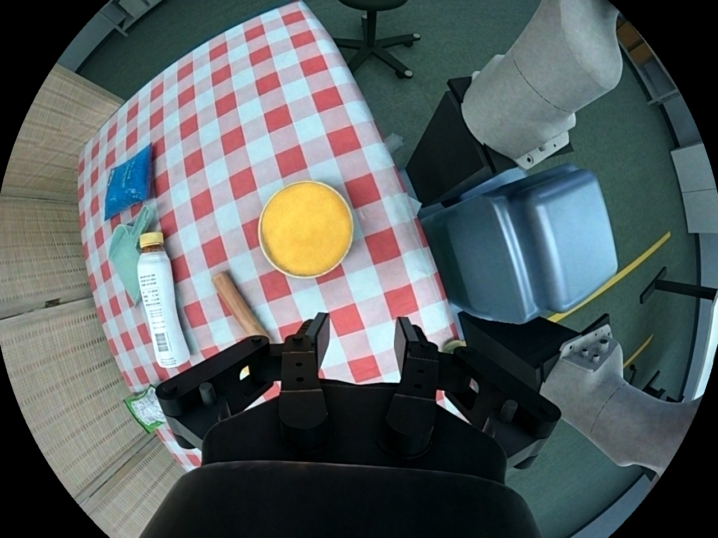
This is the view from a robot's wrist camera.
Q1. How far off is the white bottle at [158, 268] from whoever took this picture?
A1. Maybe 0.300 m.

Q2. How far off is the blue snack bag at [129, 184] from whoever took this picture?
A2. Maybe 0.293 m.

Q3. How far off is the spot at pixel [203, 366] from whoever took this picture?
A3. Maybe 0.077 m.

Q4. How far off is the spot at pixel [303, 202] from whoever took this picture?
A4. Maybe 0.286 m.

